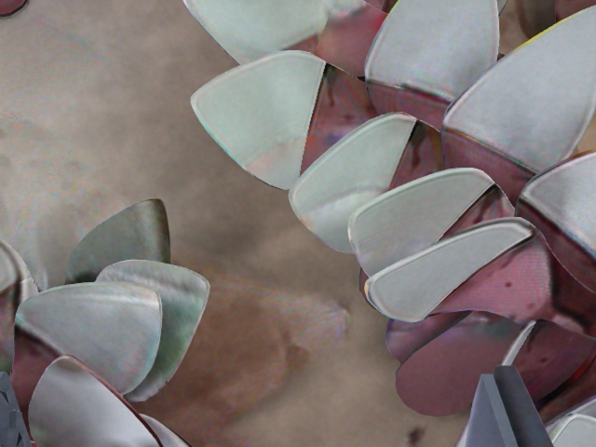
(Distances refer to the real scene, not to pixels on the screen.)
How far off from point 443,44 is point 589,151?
0.386 ft

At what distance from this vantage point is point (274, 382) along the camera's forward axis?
44.9 centimetres

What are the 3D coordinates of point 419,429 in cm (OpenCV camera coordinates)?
(8.5, 14.5, 44.1)

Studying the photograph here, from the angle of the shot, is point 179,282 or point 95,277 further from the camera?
point 95,277

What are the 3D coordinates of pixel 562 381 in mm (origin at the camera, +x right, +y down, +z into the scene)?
(165, 99, 394)

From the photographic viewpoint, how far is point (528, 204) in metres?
0.383

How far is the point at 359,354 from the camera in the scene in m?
0.453

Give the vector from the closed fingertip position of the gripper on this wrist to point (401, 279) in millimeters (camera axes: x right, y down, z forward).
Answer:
(60, -8, 189)

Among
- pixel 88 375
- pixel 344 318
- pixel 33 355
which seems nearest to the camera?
pixel 88 375

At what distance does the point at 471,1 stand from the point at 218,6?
155mm

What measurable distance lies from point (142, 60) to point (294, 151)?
0.171 m

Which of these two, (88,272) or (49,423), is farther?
(88,272)

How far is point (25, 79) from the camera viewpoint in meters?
0.502

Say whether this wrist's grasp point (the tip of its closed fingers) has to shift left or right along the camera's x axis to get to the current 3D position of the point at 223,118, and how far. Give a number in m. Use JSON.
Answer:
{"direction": "left", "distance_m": 0.033}

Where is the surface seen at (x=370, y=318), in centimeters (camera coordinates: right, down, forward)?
(5.3, 7.0, 45.9)

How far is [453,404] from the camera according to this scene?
431 millimetres

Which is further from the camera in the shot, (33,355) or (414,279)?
(33,355)

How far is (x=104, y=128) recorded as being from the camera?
0.493 m

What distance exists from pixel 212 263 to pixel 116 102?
0.495ft

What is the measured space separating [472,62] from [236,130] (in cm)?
16.6

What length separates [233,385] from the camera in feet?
1.470

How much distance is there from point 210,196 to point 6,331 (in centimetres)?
16.8

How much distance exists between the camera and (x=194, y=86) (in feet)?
1.644

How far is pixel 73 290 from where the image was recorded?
344 millimetres

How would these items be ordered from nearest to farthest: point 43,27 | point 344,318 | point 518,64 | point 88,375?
1. point 88,375
2. point 518,64
3. point 344,318
4. point 43,27

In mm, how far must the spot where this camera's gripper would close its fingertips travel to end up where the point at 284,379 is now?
340

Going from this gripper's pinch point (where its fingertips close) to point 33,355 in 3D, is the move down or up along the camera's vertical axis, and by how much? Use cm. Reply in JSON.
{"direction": "down", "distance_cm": 4.6}
